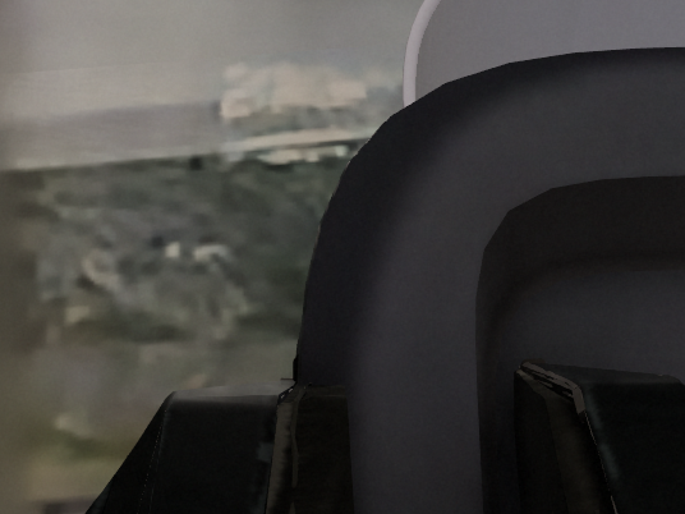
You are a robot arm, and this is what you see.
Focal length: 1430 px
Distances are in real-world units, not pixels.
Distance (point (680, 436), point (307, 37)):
283 mm.
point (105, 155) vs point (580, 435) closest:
Point (580, 435).
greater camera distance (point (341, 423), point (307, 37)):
Point (307, 37).
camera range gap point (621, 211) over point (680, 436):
40 mm.
